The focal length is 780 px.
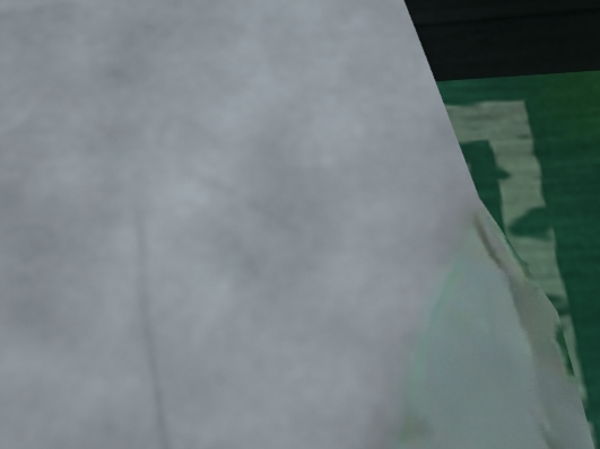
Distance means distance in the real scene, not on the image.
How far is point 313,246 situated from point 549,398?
0.400 feet

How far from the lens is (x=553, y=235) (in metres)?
0.362

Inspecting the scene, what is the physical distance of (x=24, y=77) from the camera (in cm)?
39.0

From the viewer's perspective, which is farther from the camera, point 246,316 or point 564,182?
point 564,182

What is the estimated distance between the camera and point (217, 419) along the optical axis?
327 millimetres

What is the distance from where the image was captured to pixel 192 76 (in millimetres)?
390

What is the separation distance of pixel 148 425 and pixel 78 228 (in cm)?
9.7

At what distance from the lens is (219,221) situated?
361 mm

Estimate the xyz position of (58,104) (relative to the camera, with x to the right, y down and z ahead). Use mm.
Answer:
(-117, -58, 384)

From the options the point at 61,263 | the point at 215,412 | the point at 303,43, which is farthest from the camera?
the point at 303,43

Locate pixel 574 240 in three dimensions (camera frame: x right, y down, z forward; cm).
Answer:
(12.8, 0.8, 36.1)

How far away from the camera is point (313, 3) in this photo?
40.7 cm

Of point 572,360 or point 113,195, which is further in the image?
point 113,195

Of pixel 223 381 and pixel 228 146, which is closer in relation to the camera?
pixel 223 381

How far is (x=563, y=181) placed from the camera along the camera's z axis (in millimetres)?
372

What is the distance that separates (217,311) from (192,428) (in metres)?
0.051

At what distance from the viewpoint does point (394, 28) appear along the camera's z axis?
0.400 meters

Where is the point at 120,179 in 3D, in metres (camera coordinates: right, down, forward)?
(-0.084, -0.021, 0.369)

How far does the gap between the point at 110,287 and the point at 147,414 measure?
0.196ft

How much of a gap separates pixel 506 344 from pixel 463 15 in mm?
178

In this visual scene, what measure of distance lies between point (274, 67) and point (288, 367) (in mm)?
152

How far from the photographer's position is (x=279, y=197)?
0.365m

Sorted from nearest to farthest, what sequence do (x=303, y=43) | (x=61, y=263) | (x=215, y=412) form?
(x=215, y=412) → (x=61, y=263) → (x=303, y=43)
